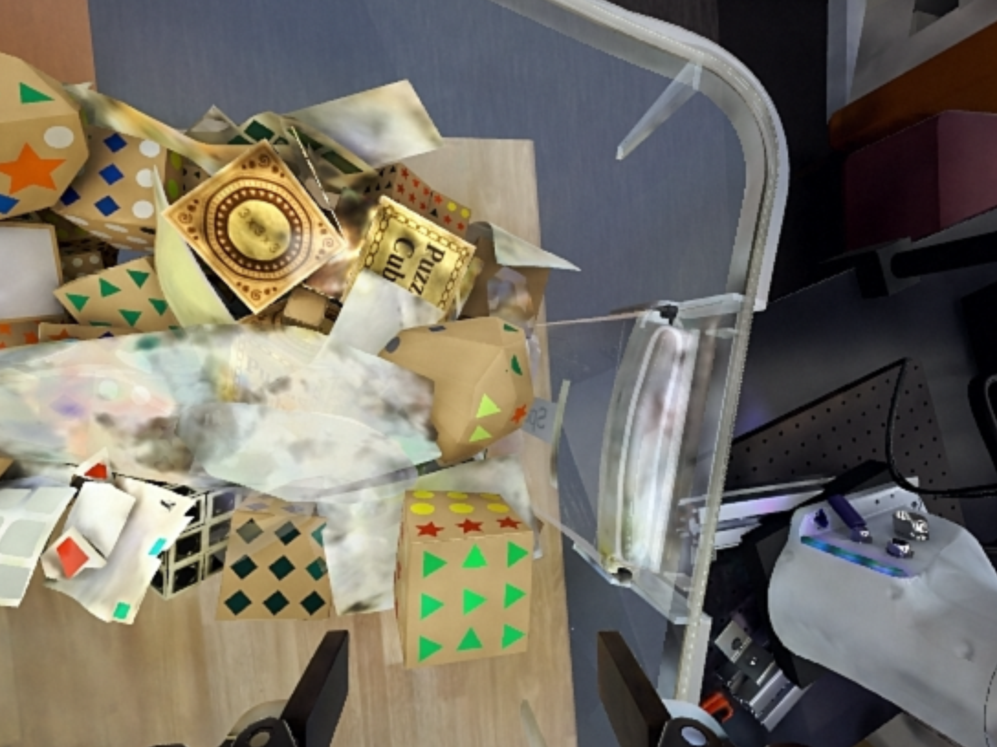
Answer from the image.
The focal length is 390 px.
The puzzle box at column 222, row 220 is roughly 6 cm across.
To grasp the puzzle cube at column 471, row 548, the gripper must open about 7 cm.
